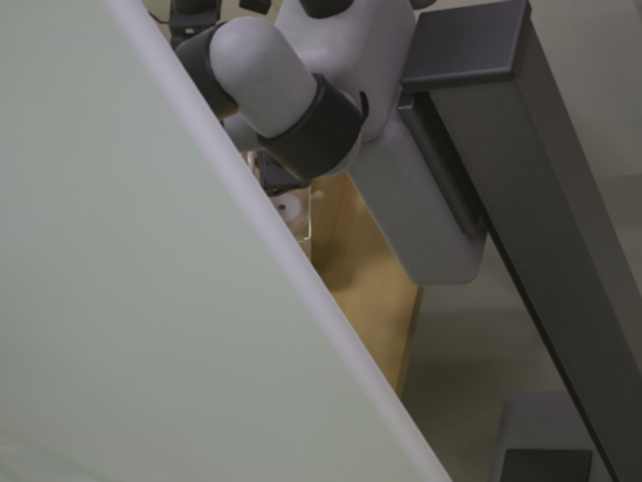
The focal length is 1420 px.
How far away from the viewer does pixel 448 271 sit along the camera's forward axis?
170.8cm

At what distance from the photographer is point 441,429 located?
107.66 inches

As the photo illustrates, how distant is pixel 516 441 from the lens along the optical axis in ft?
7.912

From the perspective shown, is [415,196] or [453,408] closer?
[415,196]

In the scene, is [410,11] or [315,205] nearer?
[410,11]

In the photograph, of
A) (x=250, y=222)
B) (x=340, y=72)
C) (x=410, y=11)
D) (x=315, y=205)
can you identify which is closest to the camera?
(x=250, y=222)

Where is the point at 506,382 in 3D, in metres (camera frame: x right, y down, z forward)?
(0.358, 0.272, 2.745)

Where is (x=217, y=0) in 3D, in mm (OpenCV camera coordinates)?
(-145, -336, 1987)

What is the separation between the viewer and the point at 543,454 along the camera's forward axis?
7.762ft

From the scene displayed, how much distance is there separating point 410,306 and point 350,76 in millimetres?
555

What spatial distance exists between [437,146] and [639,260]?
1.322m

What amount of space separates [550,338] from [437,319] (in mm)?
1076

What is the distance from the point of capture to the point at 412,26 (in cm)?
160.1

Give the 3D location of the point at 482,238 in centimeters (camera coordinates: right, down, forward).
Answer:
(19.7, -0.3, 174.0)

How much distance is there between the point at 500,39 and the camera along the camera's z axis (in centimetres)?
148.5

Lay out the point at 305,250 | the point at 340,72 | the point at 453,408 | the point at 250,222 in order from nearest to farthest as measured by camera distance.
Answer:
the point at 250,222 → the point at 340,72 → the point at 305,250 → the point at 453,408

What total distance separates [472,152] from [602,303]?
30.0cm

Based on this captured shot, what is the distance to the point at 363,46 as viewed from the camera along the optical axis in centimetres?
148.2

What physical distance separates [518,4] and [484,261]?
1.486m

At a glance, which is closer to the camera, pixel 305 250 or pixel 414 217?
pixel 414 217

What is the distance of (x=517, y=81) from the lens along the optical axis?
1475 millimetres

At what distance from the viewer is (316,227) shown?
2120 millimetres

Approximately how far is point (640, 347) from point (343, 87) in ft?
2.055
